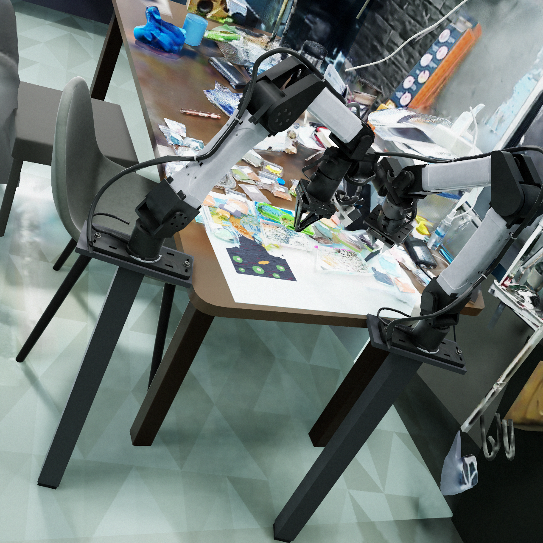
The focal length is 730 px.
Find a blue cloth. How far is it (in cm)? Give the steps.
Position in the image: (157, 30)
Edges: (146, 23), (183, 44)
Size in the image = sqrt((183 - 146)**2 + (44 - 23)**2) = 43 px
Physical size ~ 14.5 cm
Depth = focal length * physical size / size in the image = 730 * 14.5 / 43 = 246.2 cm
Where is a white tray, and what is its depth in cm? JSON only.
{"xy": [282, 237], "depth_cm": 168.9}
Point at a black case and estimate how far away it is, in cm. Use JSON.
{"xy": [216, 62], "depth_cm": 242.8}
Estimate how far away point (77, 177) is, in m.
2.03
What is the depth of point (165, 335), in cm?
201.2
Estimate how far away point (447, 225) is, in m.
1.95
